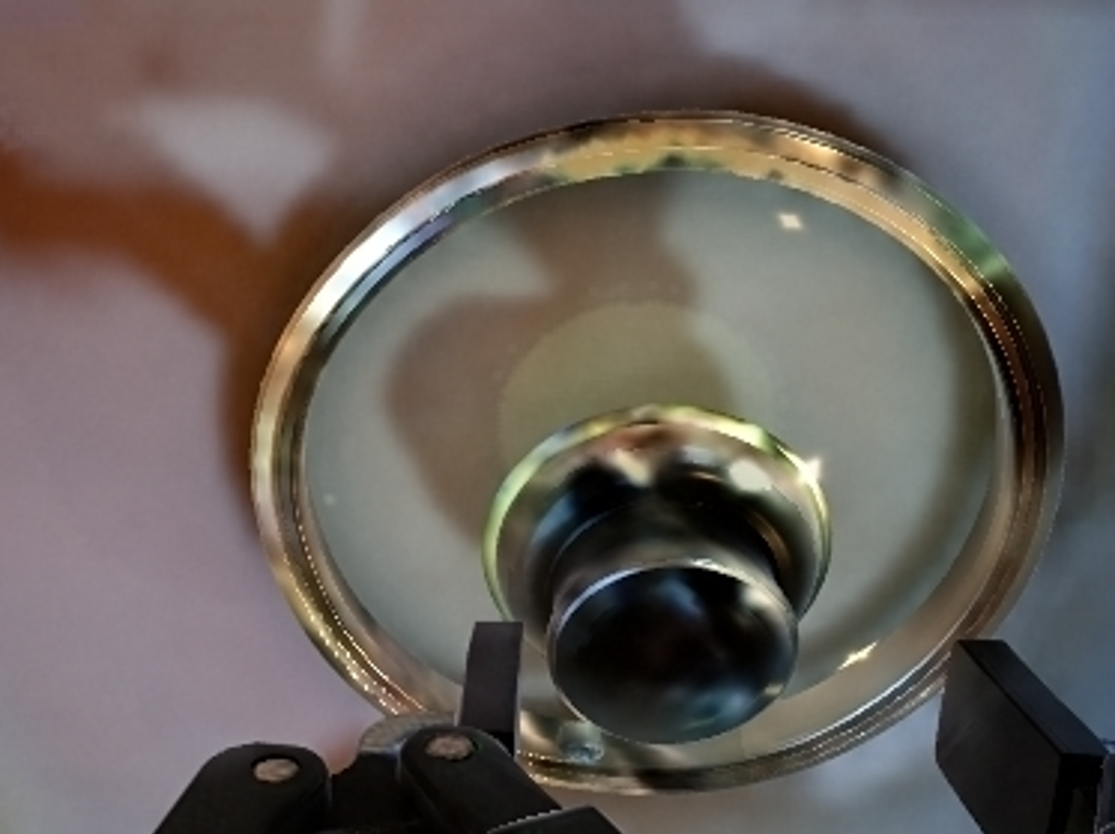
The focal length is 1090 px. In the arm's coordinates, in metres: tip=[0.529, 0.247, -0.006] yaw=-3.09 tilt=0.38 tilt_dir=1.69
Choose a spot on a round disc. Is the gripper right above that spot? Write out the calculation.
Round disc: pixel (865, 461)
Where the gripper would land: (717, 643)
Error right in the image ~ 0.029 m
Error up in the image ~ 0.016 m
Image right, in the arm's axes = (cos(yaw), sin(yaw)) = (cos(-3.09), sin(-3.09)) = (-0.999, -0.052)
Image up, in the arm's axes = (-sin(yaw), cos(yaw)) = (0.052, -0.999)
Move = error right * image right + error up * image up = 0.029 * (-0.999, -0.052) + 0.016 * (0.052, -0.999) = (-0.028, -0.017) m
Target = tip + move = (0.529, 0.247) + (-0.028, -0.017) = (0.501, 0.230) m
Length of the move = sqrt((-0.028)**2 + (-0.017)**2) = 0.033 m
Lined up (within 0.02 m)? 0.033 >= 0.02, so no
